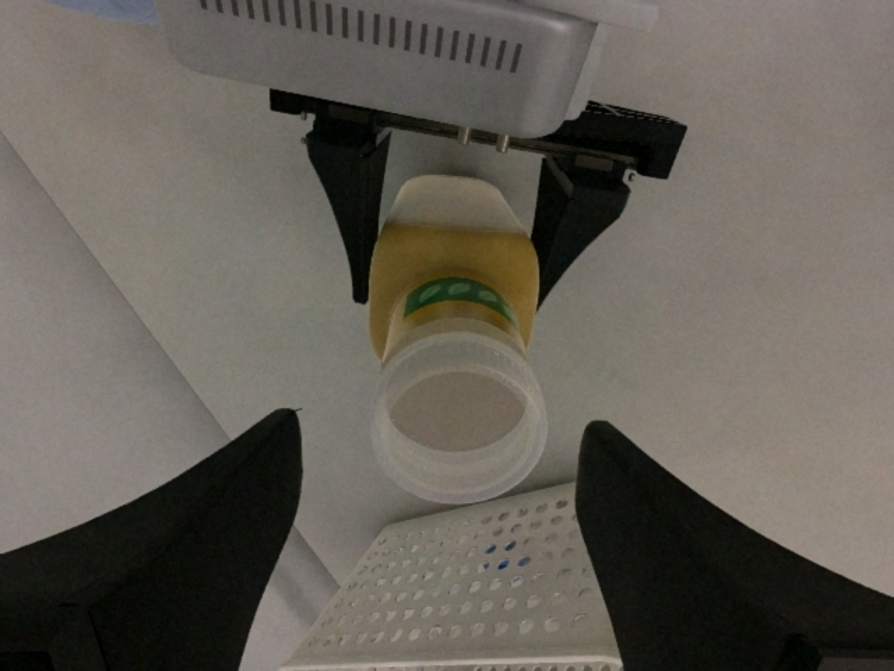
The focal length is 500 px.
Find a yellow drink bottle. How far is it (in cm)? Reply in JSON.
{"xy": [456, 228], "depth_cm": 16.9}
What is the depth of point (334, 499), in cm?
46.4
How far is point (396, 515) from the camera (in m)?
0.443
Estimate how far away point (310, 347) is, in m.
0.392
